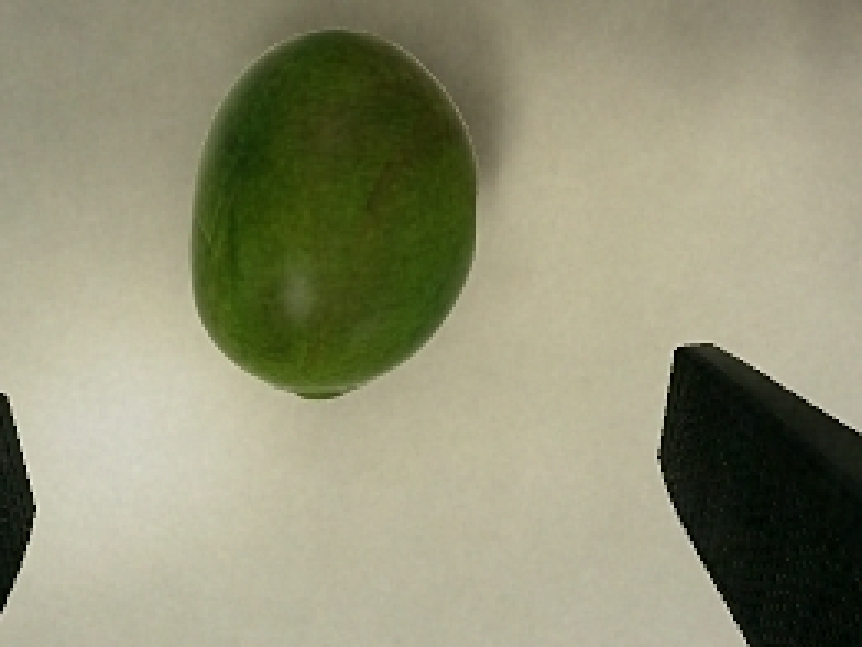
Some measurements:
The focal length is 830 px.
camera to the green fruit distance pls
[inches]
about 6.4 inches
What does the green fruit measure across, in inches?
about 2.3 inches
